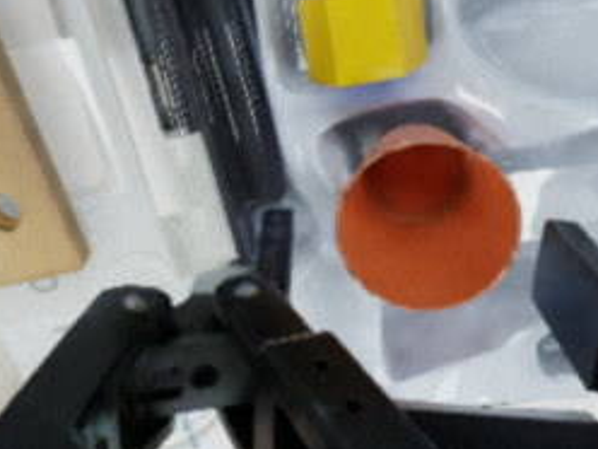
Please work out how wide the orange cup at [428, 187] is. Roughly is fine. About 4 cm.
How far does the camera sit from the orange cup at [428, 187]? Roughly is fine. About 20 cm.
